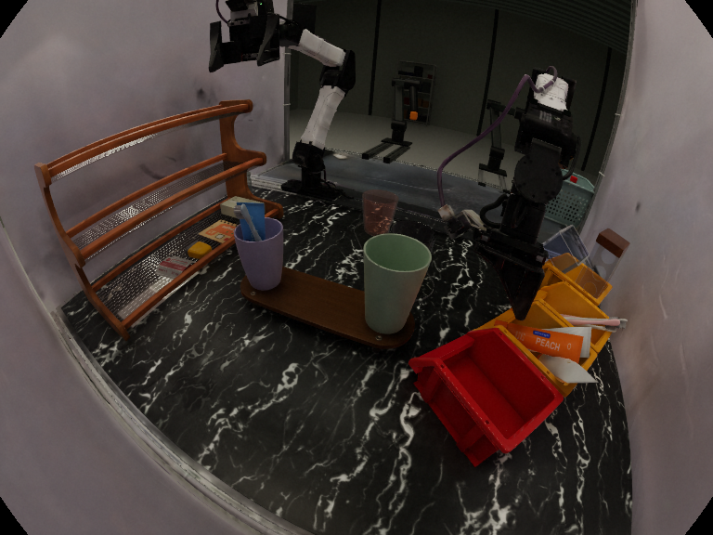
<question>Find the depth of the green cup near <391, 291>. In centimeters, please.</question>
<answer>Depth: 35.4 cm.</answer>
<question>How far is the spot at pixel <415, 402> located from the red bin near <502, 403>? In centimeters, please.</question>
<answer>approx 13.2 cm</answer>
<question>Tell me how far into the scene the spot at pixel <205, 182> sits, measured from the camera. In centimeters, please.</question>
<answer>51.8 cm, roughly.</answer>
<question>How far from the camera would you say the wooden shelf near <135, 304> is? In centimeters, please.</question>
<answer>About 43.8 cm from the camera.</answer>
